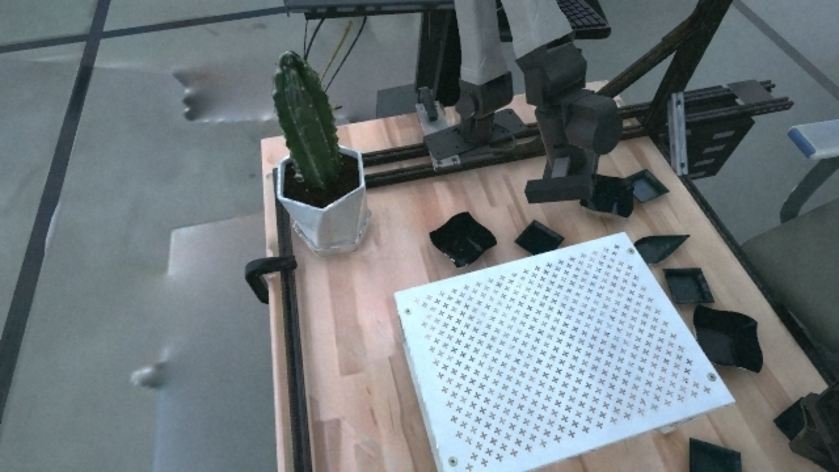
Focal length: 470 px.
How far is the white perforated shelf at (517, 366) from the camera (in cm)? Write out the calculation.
Real size ≈ 32.3 cm
Opposite edges: (416, 394), (683, 321)
Size in pixels = √((683 − 416)² + (394 − 321)²) = 277 px
Depth = focal length × real size ÷ size in pixels = 470 × 32.3 ÷ 277 = 54.8 cm
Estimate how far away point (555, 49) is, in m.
0.62
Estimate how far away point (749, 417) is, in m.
0.63
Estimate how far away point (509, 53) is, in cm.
246.8
